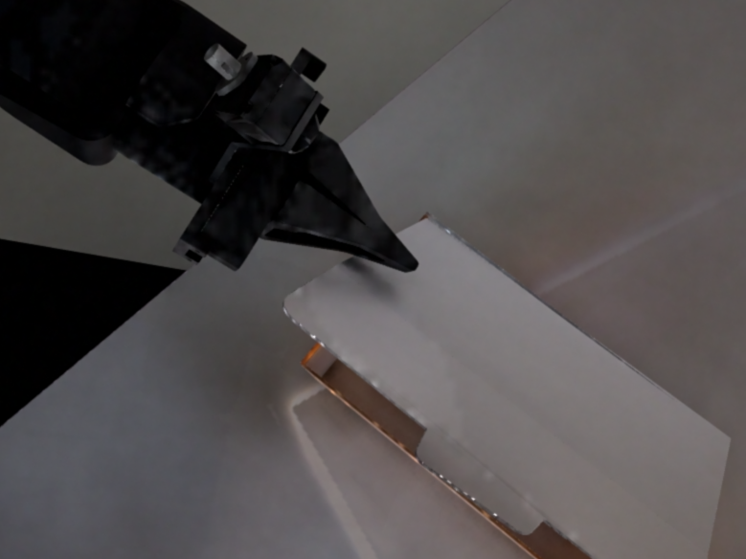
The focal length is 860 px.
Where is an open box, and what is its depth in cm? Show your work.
Pixel: (451, 344)
Edge pixels: (325, 271), (707, 556)
Apparent size = √((707 - 325)² + (556 - 271)²) = 477 px
True size ≈ 21.8 cm
Depth = focal length × true size / apparent size = 860 × 21.8 / 477 = 39.3 cm
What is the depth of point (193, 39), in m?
0.367
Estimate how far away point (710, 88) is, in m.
0.621
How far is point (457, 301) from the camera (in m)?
0.456
